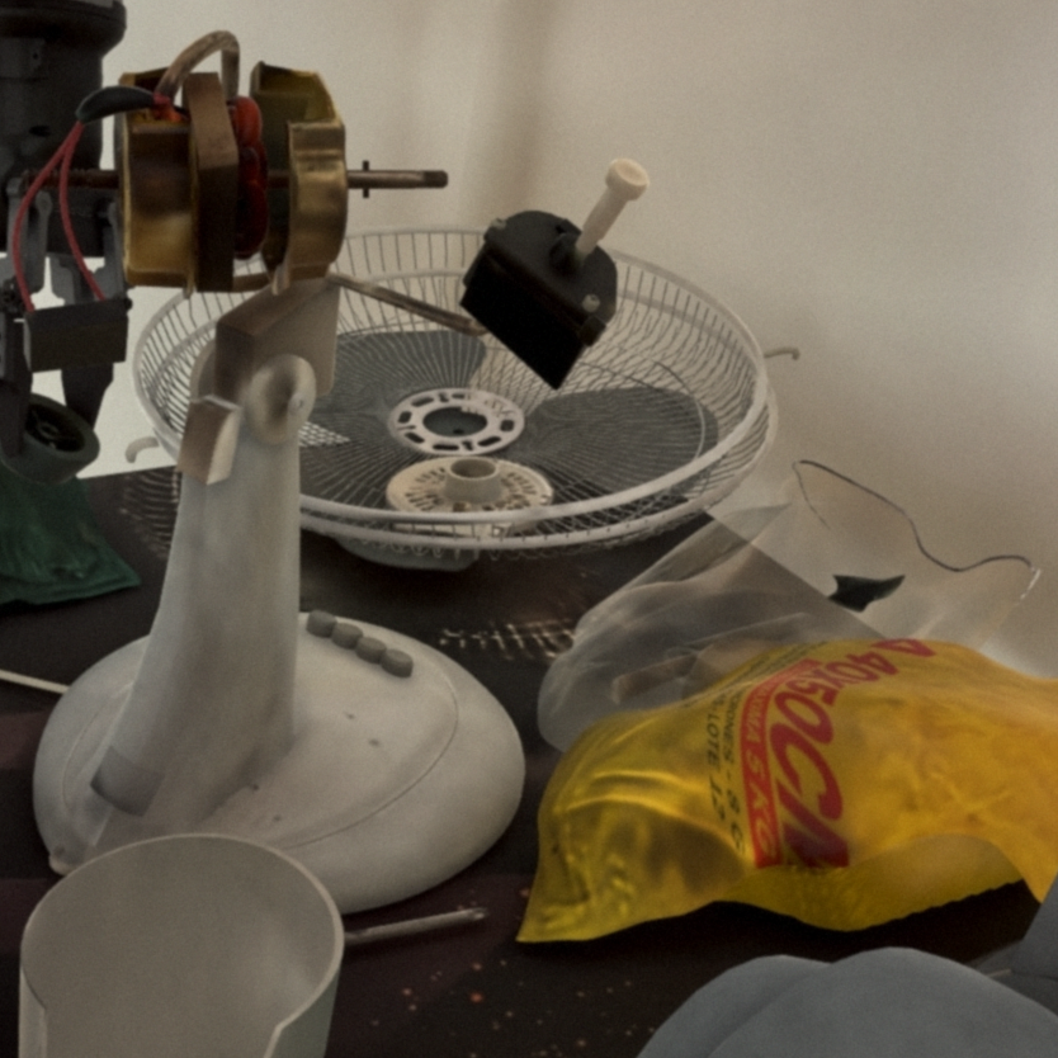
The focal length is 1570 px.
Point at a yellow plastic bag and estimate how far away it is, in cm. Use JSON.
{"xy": [802, 790], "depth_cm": 68.7}
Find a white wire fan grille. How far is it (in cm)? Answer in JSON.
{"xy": [463, 452], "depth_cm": 103.4}
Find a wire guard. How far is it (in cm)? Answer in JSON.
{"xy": [346, 529], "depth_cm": 87.4}
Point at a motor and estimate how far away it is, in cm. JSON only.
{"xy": [232, 235], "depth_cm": 59.9}
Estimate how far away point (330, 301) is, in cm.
66.1
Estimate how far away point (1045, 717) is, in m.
0.695
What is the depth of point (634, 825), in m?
0.689
